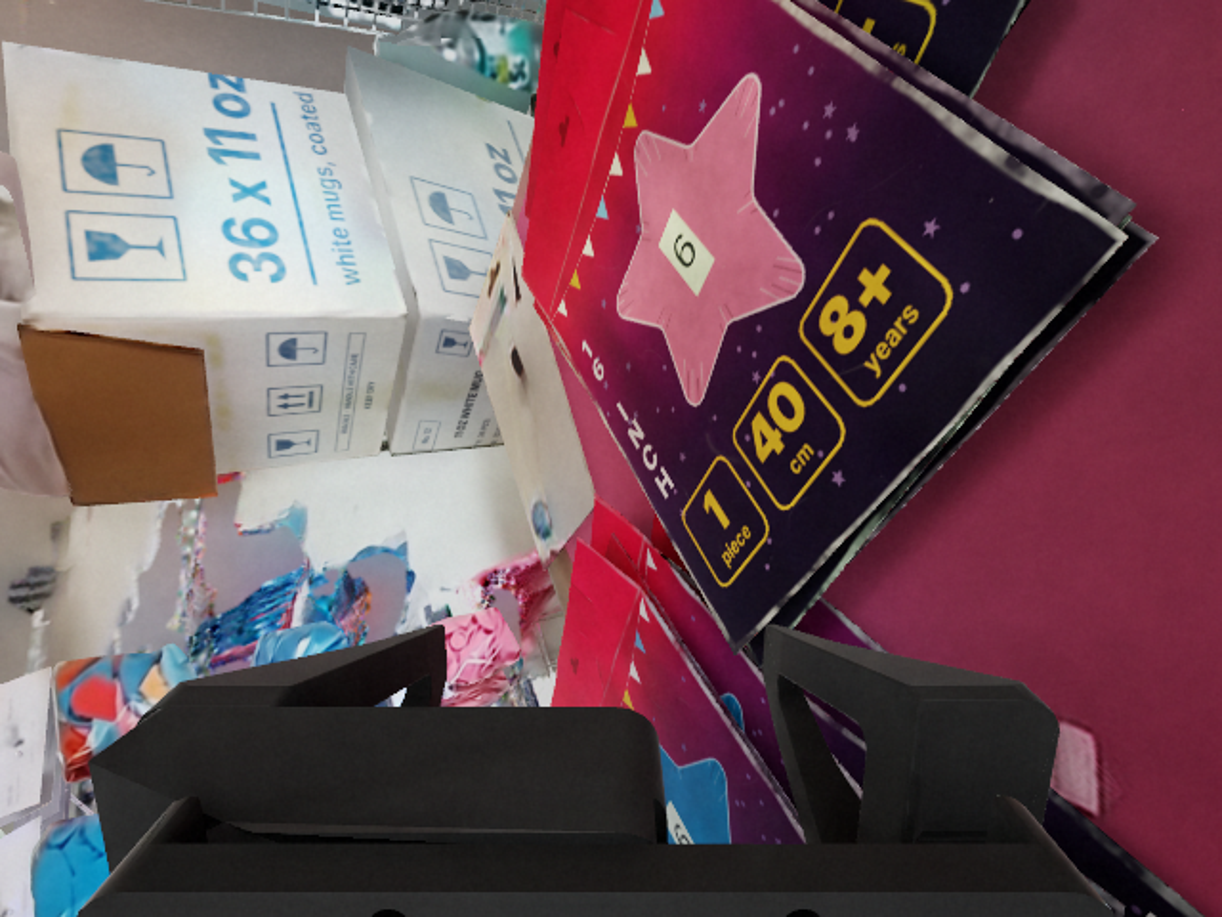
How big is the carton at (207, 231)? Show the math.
Real size ≈ 42.9 cm
Edge pixels: (199, 71), (221, 473)
Size in pixels = √((221 - 199)² + (473 - 71)²) = 403 px
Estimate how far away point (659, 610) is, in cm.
29.7
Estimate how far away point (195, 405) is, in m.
0.637
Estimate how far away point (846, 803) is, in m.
0.135
